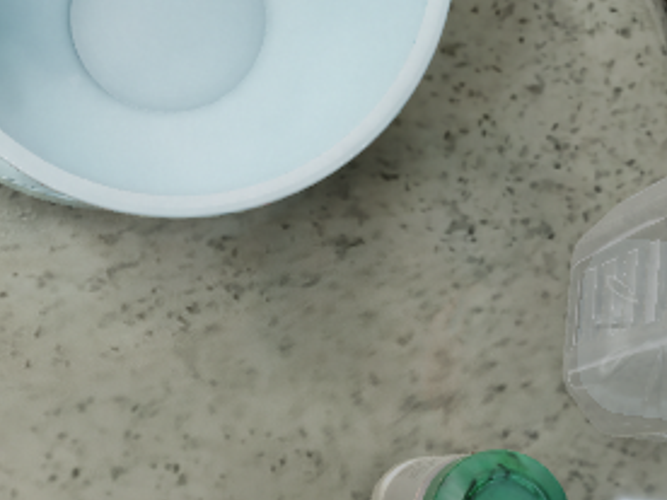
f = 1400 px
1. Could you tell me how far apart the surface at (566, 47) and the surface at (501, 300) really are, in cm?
Approx. 10.4 centimetres.
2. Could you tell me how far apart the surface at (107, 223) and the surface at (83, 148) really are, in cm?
Approx. 3.7 centimetres.
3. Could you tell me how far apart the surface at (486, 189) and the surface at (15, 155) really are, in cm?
Approx. 19.3 centimetres.
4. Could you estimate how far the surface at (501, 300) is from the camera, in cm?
Approx. 54.0 centimetres.
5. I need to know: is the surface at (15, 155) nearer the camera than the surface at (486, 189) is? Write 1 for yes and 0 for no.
1
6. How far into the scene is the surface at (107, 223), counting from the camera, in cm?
Approx. 52.2 centimetres.
